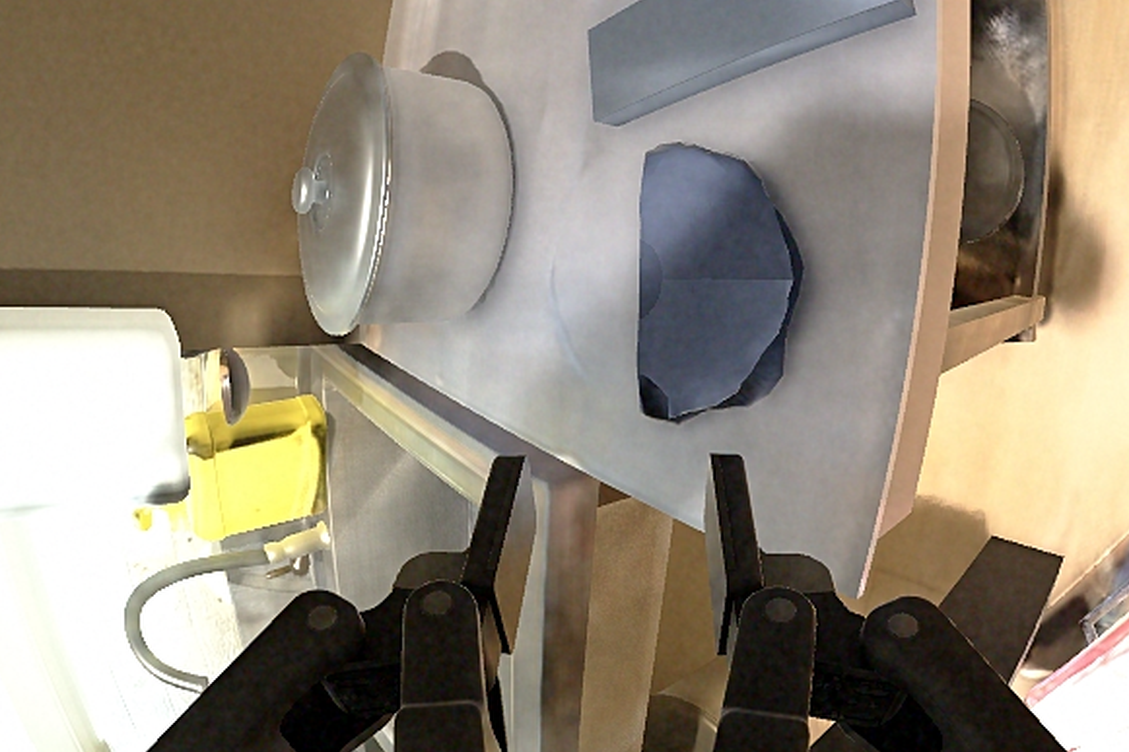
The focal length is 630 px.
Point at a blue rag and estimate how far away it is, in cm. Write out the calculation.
Location: (714, 263)
Endpoints: (719, 409), (723, 153)
Size in the image = sqrt((723 - 719)^2 + (409 - 153)^2) = 256 px
Actual size ≈ 10.4 cm
Depth = focal length * actual size / size in the image = 630 * 10.4 / 256 = 25.6 cm
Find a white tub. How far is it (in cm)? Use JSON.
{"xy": [45, 385], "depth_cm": 28.1}
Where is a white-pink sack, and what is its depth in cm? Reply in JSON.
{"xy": [1100, 714], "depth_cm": 51.4}
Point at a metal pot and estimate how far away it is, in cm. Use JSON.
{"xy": [438, 199], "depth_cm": 32.6}
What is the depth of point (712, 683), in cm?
109.1
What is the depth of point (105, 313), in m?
0.365
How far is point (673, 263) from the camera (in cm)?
26.2
